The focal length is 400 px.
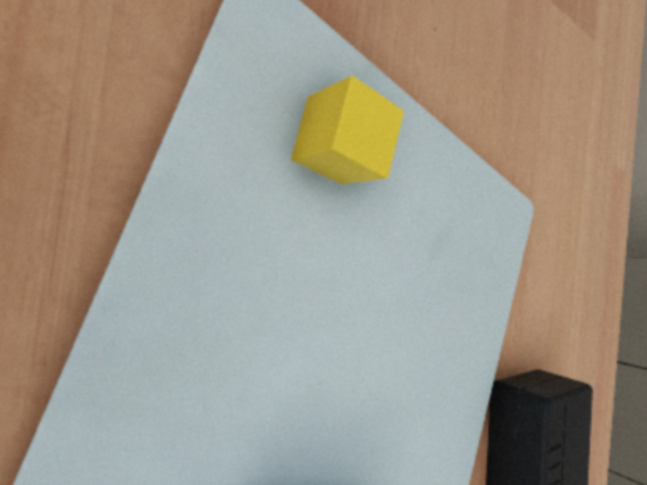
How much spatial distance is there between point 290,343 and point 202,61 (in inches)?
3.78

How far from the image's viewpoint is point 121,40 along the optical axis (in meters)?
0.109

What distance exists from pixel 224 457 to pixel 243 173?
3.58 inches

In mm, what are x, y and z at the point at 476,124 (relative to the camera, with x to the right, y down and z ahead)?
(77, -60, 209)

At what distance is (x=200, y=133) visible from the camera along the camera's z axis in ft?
0.389

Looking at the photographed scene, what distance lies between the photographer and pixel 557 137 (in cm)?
25.9

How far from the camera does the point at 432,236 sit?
0.183 metres

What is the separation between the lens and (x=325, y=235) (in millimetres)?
148

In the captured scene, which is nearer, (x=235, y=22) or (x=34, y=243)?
(x=34, y=243)

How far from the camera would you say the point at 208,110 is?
12.0cm

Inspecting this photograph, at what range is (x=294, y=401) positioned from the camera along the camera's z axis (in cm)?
14.2

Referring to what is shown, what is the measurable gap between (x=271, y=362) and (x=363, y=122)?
0.276ft

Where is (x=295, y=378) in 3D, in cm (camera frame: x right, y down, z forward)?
(-1.1, 4.8, 14.2)

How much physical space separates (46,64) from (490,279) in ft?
0.669

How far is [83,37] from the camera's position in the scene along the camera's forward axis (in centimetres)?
10.4

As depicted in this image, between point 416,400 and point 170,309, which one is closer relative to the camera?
point 170,309

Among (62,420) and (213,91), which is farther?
(213,91)

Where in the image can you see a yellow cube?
[351, 113]
